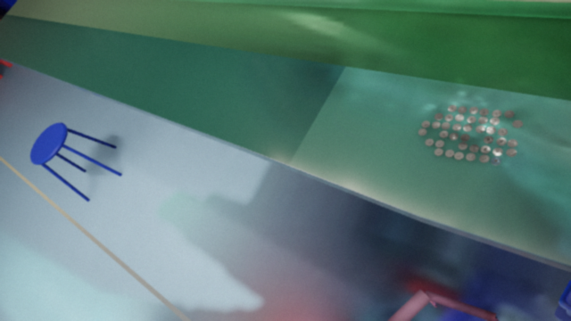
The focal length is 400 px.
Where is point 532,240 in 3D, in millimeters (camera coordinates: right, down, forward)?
(481, 156, 778)

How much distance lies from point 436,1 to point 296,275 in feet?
4.02

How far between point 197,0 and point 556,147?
1.59 m

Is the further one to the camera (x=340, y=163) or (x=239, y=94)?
(x=239, y=94)

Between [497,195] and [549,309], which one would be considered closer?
[497,195]

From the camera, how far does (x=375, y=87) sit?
3.725 ft

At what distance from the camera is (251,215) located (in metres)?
2.06

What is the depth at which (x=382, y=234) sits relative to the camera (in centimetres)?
169.4

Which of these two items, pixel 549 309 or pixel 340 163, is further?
pixel 549 309

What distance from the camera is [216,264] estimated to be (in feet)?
6.62

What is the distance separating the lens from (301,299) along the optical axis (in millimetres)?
1723

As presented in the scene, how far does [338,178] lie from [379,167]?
0.11 metres

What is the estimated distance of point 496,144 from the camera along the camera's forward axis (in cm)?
90.0

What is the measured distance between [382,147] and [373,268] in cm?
78.6

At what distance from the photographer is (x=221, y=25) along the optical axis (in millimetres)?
1664

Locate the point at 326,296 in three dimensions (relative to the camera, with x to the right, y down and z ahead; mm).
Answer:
(171, 573, 1679)

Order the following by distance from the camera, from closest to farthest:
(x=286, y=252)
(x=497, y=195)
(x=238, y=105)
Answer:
(x=497, y=195) < (x=238, y=105) < (x=286, y=252)

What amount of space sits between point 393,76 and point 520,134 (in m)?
0.37

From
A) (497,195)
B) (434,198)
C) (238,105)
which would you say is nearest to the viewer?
(497,195)

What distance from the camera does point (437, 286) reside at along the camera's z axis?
150.1 cm

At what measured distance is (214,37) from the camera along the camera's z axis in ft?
5.40

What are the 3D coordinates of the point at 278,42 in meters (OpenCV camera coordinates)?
(-0.024, -0.426, 1.435)

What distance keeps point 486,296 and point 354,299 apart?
486 millimetres
